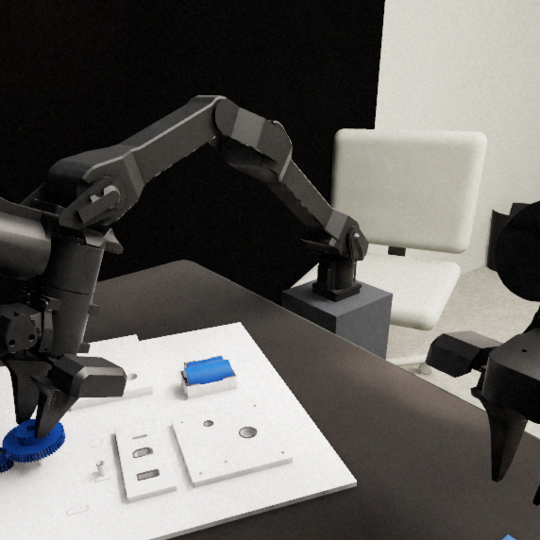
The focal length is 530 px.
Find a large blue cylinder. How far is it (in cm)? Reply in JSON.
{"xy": [210, 371], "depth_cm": 66.7}
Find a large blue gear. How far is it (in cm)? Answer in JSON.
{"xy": [15, 441], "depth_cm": 54.8}
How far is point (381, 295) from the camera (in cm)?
92.8
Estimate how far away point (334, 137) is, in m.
1.967
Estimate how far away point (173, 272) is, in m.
1.071
